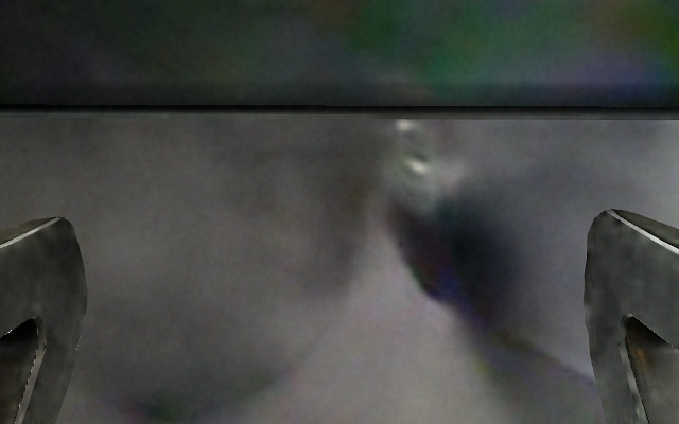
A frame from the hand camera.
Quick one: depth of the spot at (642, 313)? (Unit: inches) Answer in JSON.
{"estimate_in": 3.0}
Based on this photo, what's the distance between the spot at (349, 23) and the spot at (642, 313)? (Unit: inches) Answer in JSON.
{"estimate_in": 1.8}
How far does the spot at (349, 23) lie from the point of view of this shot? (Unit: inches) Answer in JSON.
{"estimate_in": 2.6}
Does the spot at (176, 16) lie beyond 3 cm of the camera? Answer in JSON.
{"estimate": true}
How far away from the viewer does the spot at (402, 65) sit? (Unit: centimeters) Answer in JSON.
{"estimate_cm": 6.7}
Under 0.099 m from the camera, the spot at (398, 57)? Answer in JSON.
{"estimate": true}
